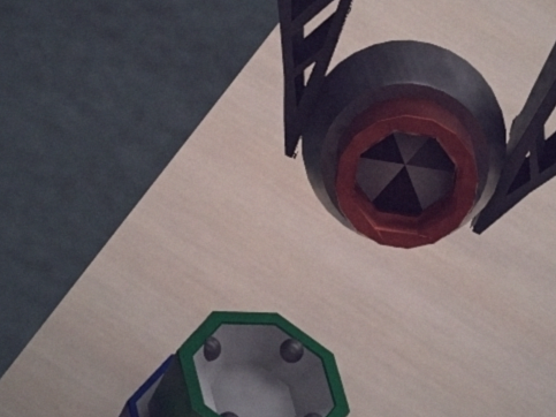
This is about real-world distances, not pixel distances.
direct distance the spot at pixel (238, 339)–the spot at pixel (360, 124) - 6.5 cm
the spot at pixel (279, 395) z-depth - 50.0 cm
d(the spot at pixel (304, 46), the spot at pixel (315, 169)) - 2.1 cm
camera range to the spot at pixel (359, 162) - 45.9 cm
